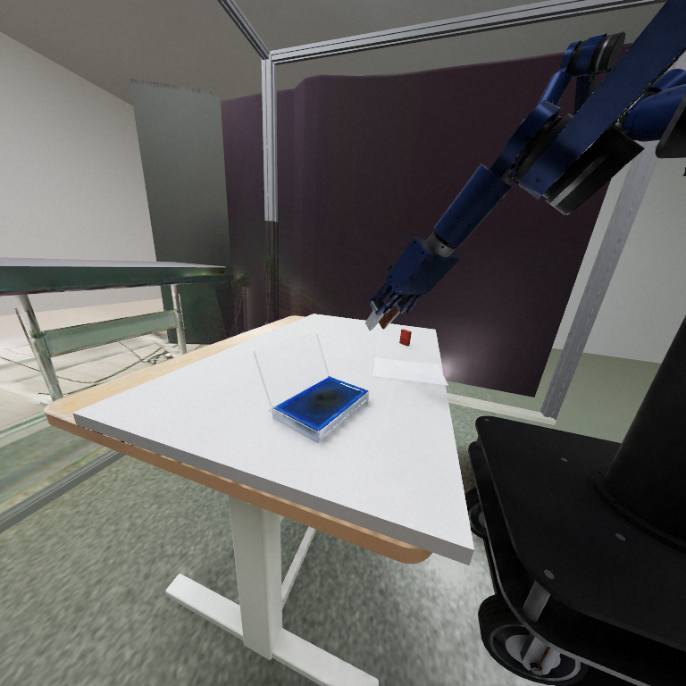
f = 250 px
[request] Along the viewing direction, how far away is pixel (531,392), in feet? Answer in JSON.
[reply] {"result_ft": 6}
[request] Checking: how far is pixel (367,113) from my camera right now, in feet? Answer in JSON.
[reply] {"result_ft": 5}
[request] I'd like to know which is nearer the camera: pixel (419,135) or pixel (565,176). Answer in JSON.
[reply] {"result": "pixel (565,176)"}
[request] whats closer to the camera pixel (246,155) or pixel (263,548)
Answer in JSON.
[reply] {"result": "pixel (263,548)"}
